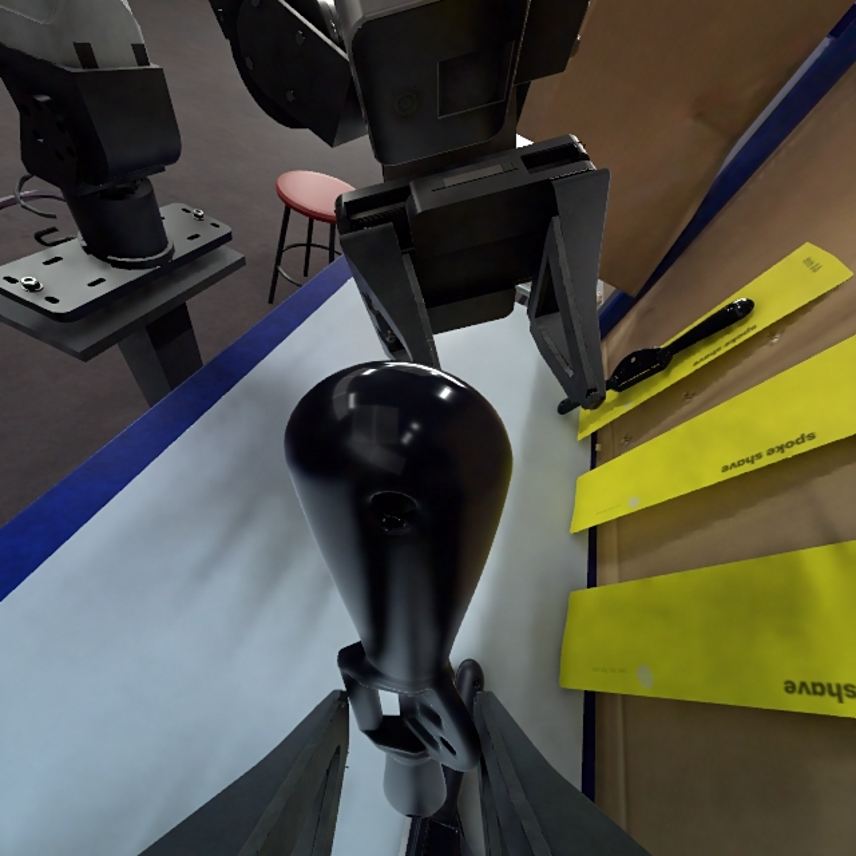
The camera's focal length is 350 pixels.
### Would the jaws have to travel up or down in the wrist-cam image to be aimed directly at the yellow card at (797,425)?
Up.

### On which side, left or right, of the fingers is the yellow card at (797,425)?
Right.

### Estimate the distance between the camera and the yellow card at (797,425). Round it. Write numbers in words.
Nine inches.

